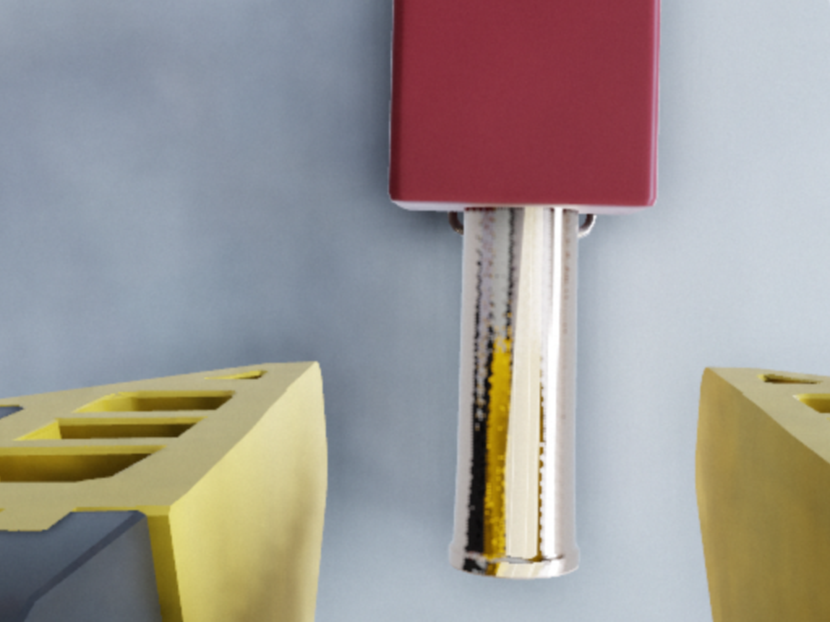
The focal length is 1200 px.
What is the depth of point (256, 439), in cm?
8.5
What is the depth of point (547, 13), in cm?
13.5
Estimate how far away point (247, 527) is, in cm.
8.1
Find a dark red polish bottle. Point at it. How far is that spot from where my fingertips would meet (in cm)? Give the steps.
Where the fingertips would meet: pixel (510, 432), depth ≈ 12.5 cm
Dark red polish bottle: pixel (526, 33), depth ≈ 13.5 cm
Ahead = object depth − fingertip depth = 13.5 − 12.5 = 1.0 cm
Right of the fingertips ≈ 0.2 cm
Down from the fingertips ≈ -4.3 cm
Straight-line distance = √(ahead² + right² + down²) = √(1.0² + 0.2² + (-4.3)²) = 4.4 cm
